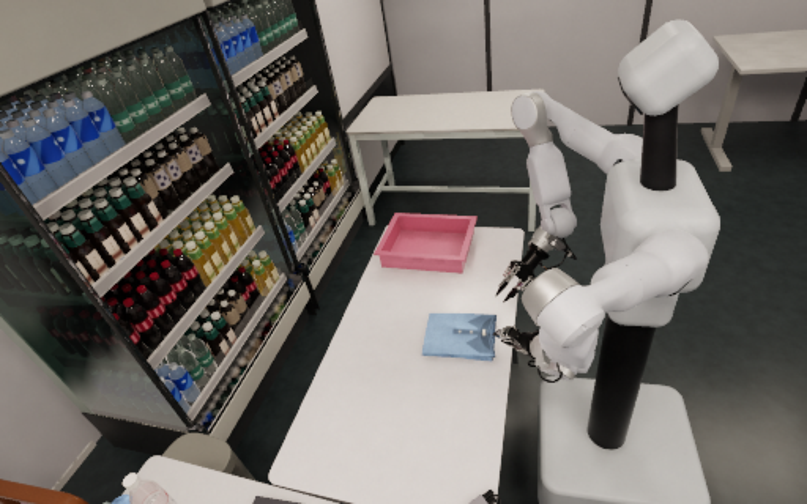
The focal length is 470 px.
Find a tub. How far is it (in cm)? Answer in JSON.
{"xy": [421, 232], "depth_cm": 198.3}
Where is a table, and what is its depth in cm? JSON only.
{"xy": [388, 117], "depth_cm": 308.1}
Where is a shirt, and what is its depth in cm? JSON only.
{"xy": [467, 328], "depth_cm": 149.8}
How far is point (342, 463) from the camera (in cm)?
122.6
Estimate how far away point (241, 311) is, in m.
2.239
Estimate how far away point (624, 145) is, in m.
1.218
